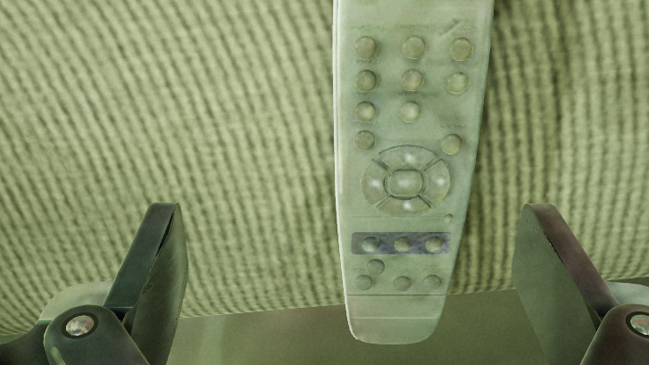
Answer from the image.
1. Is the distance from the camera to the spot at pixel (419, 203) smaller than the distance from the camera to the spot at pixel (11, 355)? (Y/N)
N
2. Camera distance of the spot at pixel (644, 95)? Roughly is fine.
roughly 22 centimeters
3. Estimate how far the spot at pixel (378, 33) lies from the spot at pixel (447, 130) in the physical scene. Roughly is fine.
roughly 4 centimeters
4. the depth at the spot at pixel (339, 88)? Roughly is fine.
roughly 19 centimeters
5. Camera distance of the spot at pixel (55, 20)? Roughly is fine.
roughly 21 centimeters
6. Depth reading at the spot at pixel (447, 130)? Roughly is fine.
roughly 20 centimeters
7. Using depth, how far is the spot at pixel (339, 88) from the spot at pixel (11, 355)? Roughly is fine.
roughly 12 centimeters
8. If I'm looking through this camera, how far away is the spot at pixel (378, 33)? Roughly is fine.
roughly 18 centimeters
